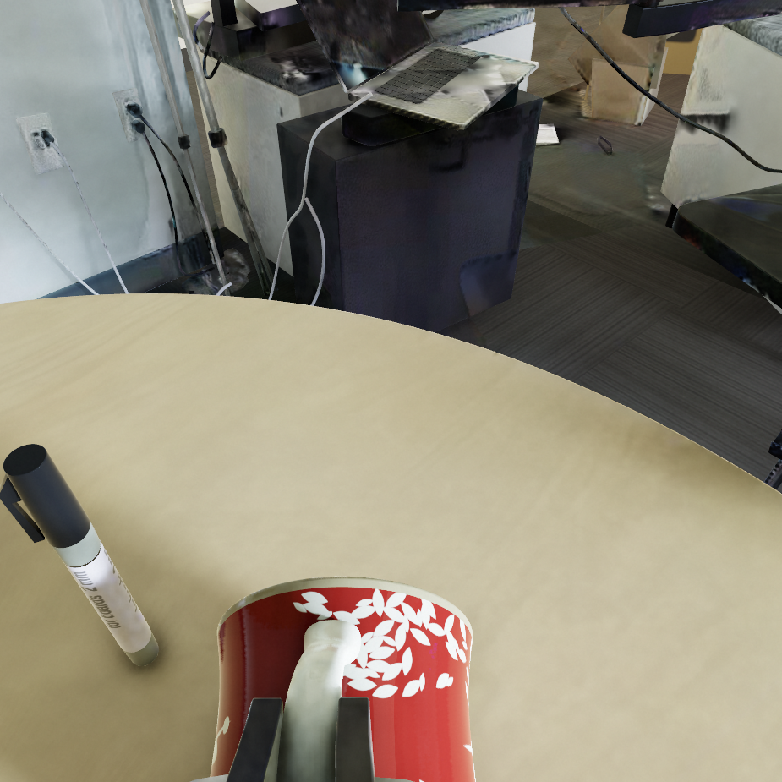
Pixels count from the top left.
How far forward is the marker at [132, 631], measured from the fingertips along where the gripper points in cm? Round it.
12 centimeters.
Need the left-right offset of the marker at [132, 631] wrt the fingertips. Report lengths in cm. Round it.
About 8 centimeters left.
